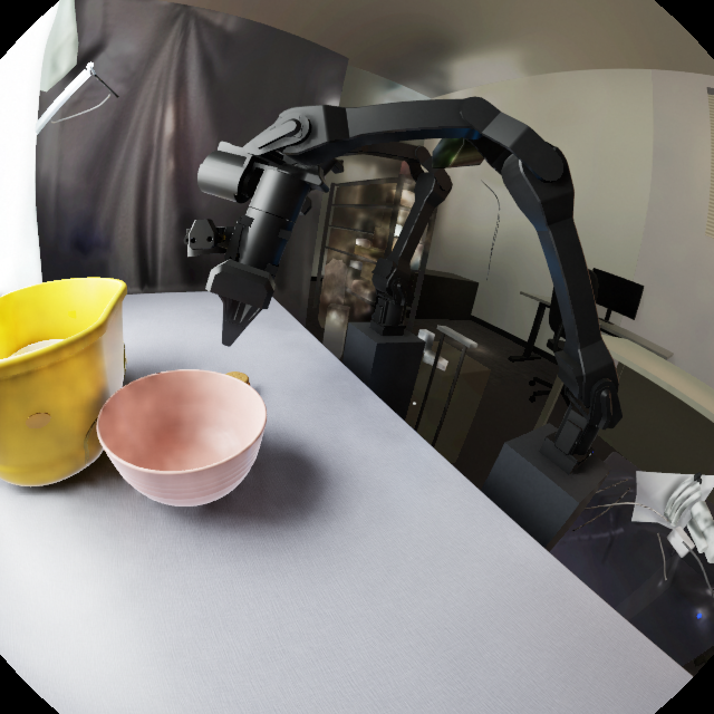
The pink bowl located at (164,416) is how far from the camera?
[1] 137 mm
[2] 285 mm

[2]

Estimate the distance between the camera and point (235,365).
[1] 485 mm
[2] 238 mm

[1]

What is the distance between the camera and point (357,489)?
[1] 138 mm
[2] 294 mm
[3] 65 mm
[4] 31 mm

[2]

In this picture, how far from the camera is point (295,115)?
[1] 2448 mm
[2] 1144 mm
[3] 250 mm
[4] 535 mm

[3]

